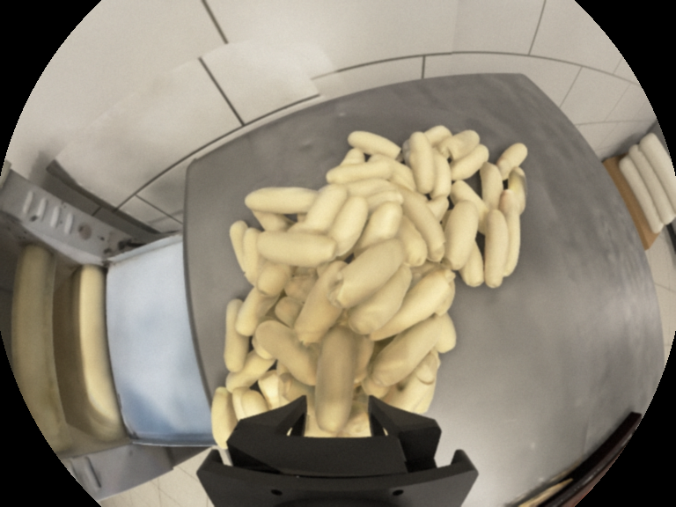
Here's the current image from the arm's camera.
### how far do I still have to push forward to be even with the spot at [461, 158]
10.4 centimetres

### Based on the hand-eye camera, up or down to aim at the spot at [461, 158]?
up

### What's the sideways correction so the jaws line up with the spot at [461, 158]?
right: 15.5 centimetres

